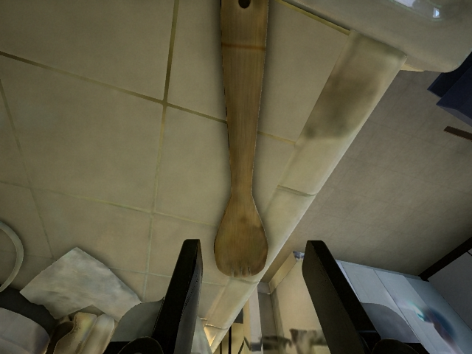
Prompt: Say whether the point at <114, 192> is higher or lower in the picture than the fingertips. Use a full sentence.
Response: In the picture, the point at <114, 192> appears higher than the fingertips.

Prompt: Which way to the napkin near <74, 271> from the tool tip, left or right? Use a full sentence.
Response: In this image, the napkin near <74, 271> sits on the gripper's left.

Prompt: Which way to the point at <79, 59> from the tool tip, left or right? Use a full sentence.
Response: In this image, the point at <79, 59> sits on the gripper's left.

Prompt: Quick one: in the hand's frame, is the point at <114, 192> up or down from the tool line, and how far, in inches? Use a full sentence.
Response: In gripper coordinates, the vertical correction needed to align with the point at <114, 192> is 0.8 in down.

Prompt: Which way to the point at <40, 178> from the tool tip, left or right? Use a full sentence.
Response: In this image, the point at <40, 178> sits on the gripper's left.

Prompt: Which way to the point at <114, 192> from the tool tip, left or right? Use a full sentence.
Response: In this image, the point at <114, 192> sits on the gripper's left.

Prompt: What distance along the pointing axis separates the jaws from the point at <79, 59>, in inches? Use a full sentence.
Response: Counting only the direction the gripper points, the point at <79, 59> is ahead of the jaw tips by 3.1 in.

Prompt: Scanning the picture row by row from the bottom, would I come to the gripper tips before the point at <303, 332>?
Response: No.

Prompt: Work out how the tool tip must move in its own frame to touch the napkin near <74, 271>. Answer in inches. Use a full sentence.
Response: Using the gripper's own axes, the move from the fingertips to the napkin near <74, 271> is 8.0 in left, 5.1 in down and 3.8 in forward.

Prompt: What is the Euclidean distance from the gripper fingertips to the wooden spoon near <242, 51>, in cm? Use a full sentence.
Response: The wooden spoon near <242, 51> lies roughly 11.7 cm from the fingertips.

